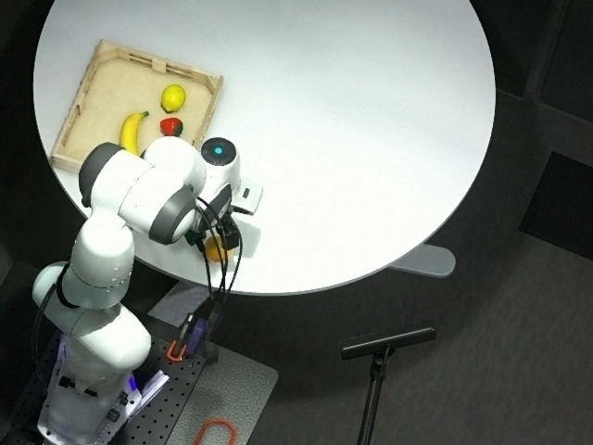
The depth at the surface at 389,400 is 17.0 ft.
From where the picture was taken, the yellow banana seen at 128,130 is about 14.9 ft away.
The yellow lemon seen at 177,95 is at a depth of 15.0 ft.
The red strawberry seen at 173,128 sits 15.0 ft from the camera.
The camera sees the surface at 94,49 at a depth of 15.4 ft.
